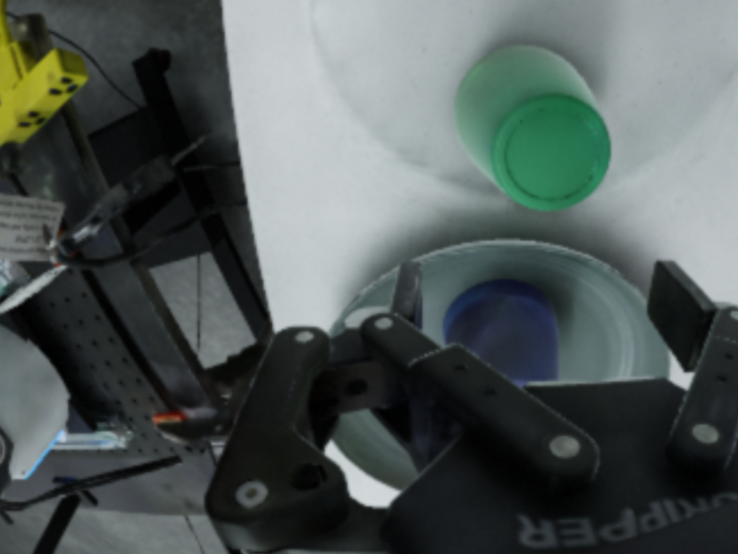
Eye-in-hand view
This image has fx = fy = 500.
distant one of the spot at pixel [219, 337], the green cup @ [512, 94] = the spot at pixel [219, 337]
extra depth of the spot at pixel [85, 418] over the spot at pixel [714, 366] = 370 mm
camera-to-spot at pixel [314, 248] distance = 315 mm
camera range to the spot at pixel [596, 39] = 226 mm
